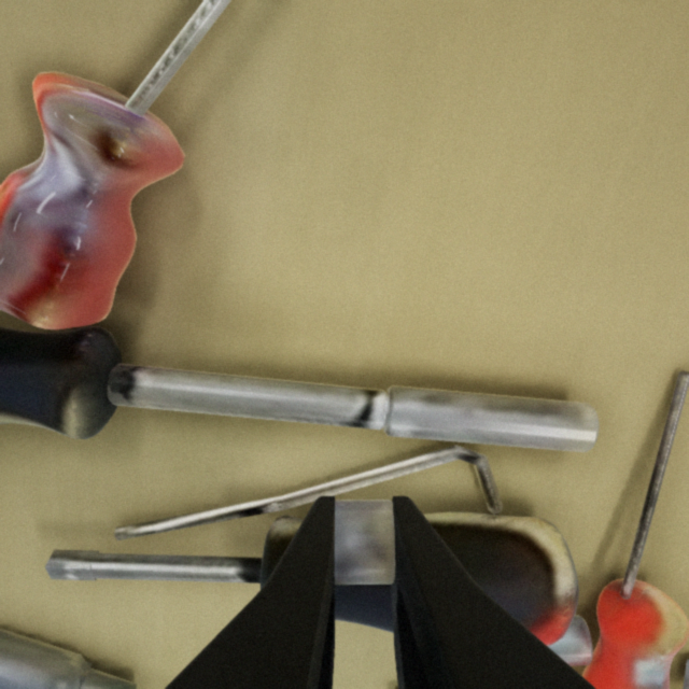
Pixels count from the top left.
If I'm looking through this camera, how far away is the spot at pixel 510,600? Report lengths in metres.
It's 0.142 m away.

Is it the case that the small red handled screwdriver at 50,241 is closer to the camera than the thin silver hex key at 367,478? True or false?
True.

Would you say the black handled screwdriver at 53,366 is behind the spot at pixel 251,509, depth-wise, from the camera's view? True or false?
False.

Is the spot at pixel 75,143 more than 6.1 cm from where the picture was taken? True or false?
True.

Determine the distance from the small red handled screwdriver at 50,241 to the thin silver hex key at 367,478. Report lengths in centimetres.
About 9.2 cm.

